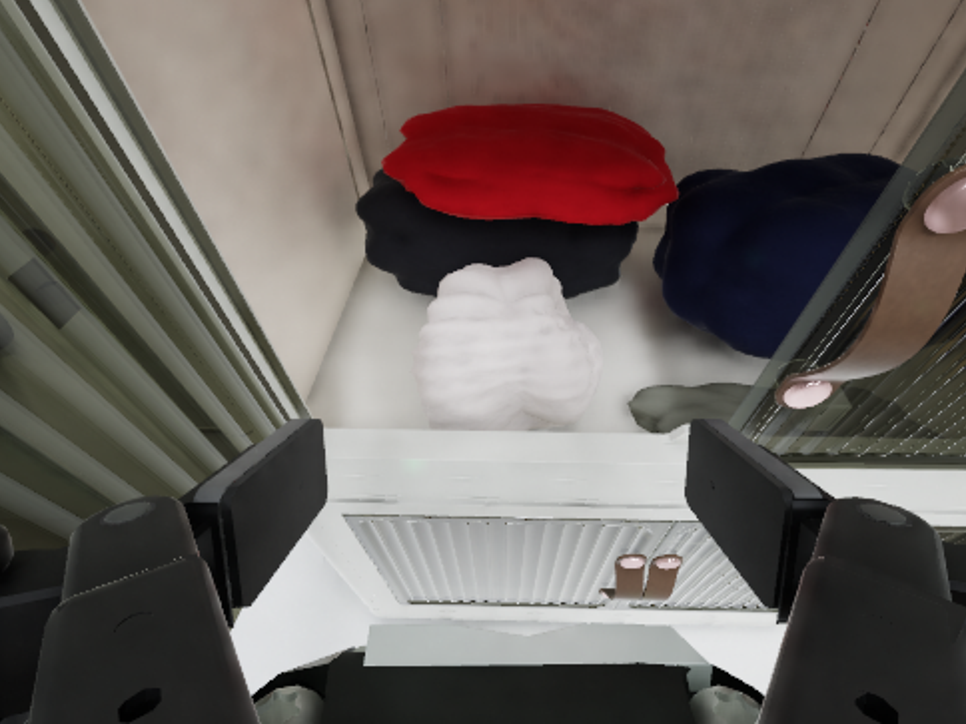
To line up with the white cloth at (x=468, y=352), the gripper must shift left.
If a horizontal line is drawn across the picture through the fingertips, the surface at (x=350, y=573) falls below it.
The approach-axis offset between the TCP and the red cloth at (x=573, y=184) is 5.8 inches.
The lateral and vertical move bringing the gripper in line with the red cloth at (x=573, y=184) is 1.5 inches right and 3.5 inches up.
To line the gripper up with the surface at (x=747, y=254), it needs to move 5.3 inches right.
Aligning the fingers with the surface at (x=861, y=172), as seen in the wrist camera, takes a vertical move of 4.0 inches up.
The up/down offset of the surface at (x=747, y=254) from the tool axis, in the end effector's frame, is 2.0 inches up.
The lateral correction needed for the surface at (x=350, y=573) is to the left.
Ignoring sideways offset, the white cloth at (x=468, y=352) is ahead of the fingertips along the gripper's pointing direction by 3.8 inches.
